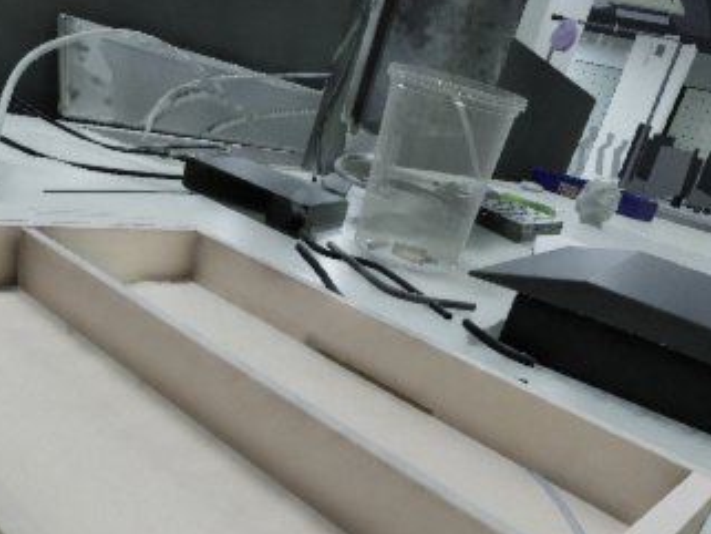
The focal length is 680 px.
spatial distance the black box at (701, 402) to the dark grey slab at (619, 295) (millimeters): 68
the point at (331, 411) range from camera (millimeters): 236
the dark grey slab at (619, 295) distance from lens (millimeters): 364
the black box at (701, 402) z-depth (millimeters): 354
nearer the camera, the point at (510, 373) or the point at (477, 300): point at (510, 373)
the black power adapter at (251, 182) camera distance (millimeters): 572
